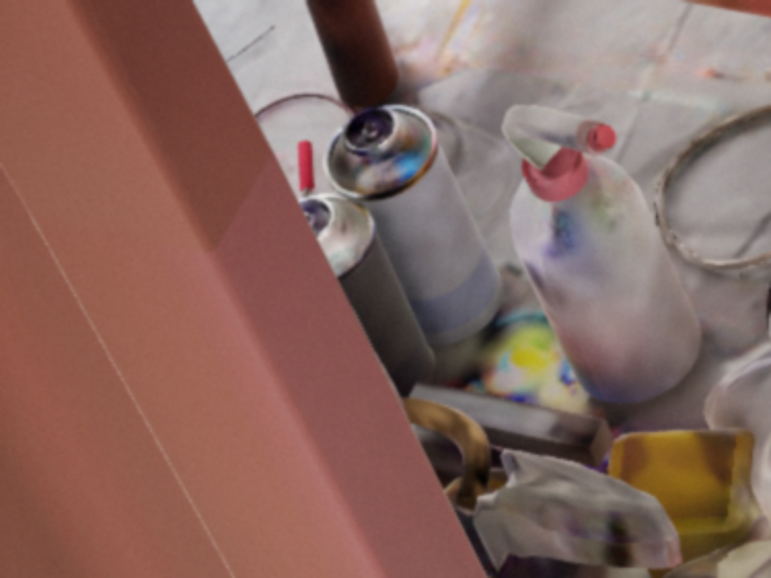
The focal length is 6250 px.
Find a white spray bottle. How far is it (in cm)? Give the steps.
Location: (558, 212)
Endpoints: (528, 276), (653, 220)
Apparent span = sqrt((653 - 528)^2 + (276 - 220)^2) = 137 px
Actual span ≈ 7.0 cm
Distance = focal length * actual span / apparent span = 6250 * 7.0 / 137 = 319.3 cm
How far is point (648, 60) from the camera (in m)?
3.426
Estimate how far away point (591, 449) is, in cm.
317.7
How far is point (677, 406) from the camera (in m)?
3.279
